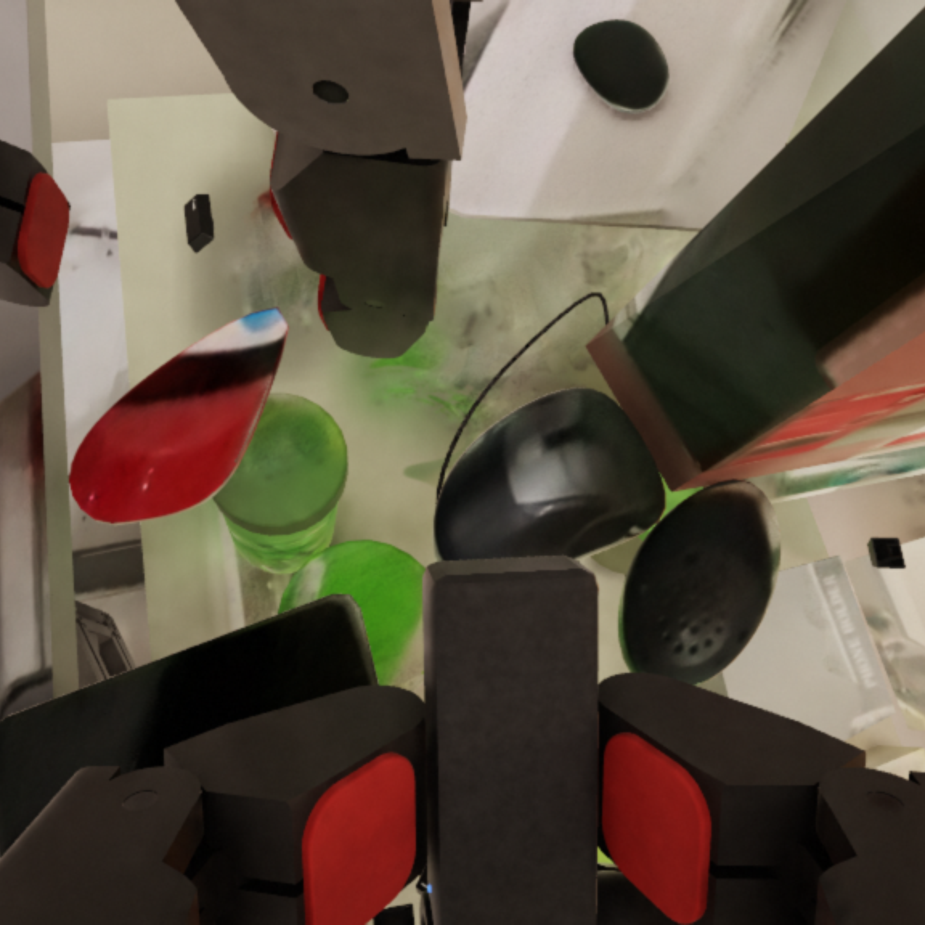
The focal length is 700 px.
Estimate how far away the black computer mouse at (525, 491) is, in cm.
39.0
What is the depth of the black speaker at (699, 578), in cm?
37.4
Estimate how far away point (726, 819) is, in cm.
13.7
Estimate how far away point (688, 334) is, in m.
0.339
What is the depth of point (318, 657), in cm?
34.0
